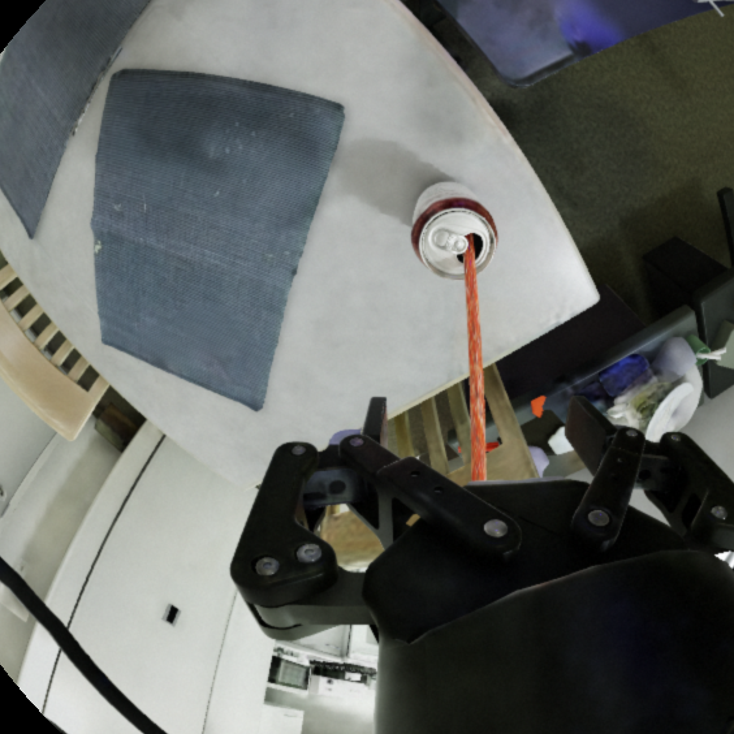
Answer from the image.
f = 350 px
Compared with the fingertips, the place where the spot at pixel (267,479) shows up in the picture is lower.
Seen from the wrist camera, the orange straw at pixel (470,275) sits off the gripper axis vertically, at 5.3 centimeters up.
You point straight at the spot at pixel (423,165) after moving 2.5 centimeters left and 15.5 centimeters up.
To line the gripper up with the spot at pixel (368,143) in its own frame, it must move 17.8 centimeters up.
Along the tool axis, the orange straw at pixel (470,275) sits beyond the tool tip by 8.8 centimeters.
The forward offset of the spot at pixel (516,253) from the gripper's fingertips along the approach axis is 22.6 centimeters.
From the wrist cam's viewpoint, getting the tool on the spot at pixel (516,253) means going up.
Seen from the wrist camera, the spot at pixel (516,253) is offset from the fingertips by 7.6 centimeters right.
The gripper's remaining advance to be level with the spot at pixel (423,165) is 20.2 centimeters.
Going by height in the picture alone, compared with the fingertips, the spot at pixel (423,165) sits higher.
